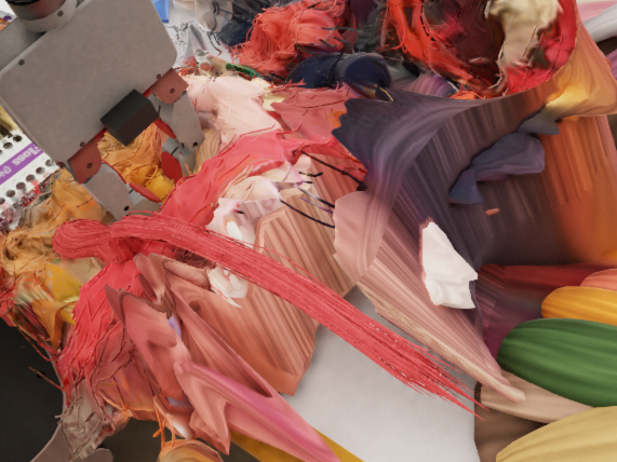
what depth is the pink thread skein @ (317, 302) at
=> 24.5 in
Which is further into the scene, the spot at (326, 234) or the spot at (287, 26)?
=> the spot at (287, 26)
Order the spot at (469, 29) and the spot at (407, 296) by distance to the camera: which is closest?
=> the spot at (407, 296)
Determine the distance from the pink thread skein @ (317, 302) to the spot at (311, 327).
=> 7.8 in
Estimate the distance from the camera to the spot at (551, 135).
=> 29.8 in
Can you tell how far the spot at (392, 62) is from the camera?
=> 37.1 in
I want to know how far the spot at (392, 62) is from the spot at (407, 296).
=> 12.9 in
